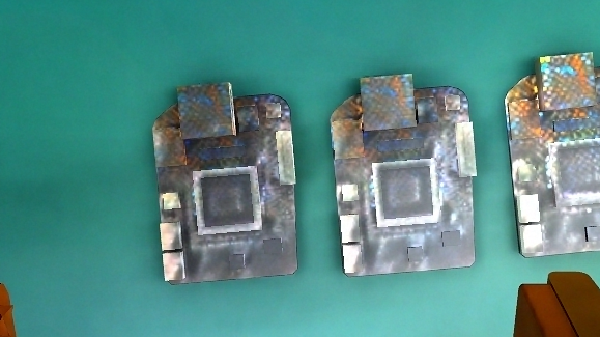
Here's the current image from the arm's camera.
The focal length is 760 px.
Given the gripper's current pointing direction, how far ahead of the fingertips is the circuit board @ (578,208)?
12.5 cm.
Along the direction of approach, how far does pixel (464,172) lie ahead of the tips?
12.6 cm.
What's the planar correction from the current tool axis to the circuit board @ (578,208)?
Right by 7.7 cm, then down by 4.4 cm.
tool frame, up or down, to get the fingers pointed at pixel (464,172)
Down.
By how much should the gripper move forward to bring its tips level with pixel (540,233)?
12.0 cm.
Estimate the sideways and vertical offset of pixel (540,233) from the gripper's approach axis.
Right by 6.5 cm, then down by 4.9 cm.
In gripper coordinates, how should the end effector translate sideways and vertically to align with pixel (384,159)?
Right by 2.2 cm, then down by 3.1 cm.
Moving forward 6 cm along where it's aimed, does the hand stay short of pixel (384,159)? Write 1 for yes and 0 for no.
1
